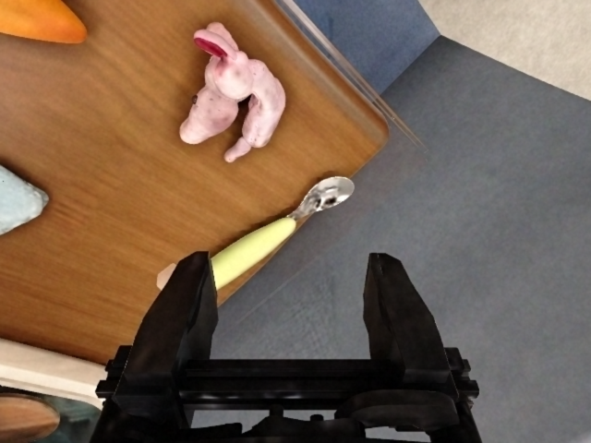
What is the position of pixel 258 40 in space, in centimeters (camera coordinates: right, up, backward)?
(-2.0, 9.7, -20.7)

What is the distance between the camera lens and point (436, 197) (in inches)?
12.89

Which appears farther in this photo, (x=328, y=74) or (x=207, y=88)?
(x=328, y=74)

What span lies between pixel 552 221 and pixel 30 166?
314 mm

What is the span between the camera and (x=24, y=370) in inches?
11.36

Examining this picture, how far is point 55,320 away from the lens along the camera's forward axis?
0.299 m

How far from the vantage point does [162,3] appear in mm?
188

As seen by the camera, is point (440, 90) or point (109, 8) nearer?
point (109, 8)

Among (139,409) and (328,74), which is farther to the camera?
(328,74)

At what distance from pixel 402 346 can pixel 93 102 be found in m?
0.199

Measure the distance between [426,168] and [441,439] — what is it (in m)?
0.290

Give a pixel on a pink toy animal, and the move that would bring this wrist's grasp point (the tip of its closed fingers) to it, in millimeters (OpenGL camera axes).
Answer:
(230, 75), offset (-29, 90, -50)

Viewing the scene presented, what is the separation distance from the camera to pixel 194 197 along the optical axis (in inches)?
10.15

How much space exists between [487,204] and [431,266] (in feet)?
0.199

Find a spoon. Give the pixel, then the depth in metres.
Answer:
(341, 185), 0.271 metres

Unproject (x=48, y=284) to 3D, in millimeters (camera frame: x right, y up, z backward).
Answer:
(-175, -45, -276)

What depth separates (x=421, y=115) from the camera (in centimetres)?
38.9

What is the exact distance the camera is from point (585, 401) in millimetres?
188

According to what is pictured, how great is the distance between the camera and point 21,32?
165 mm
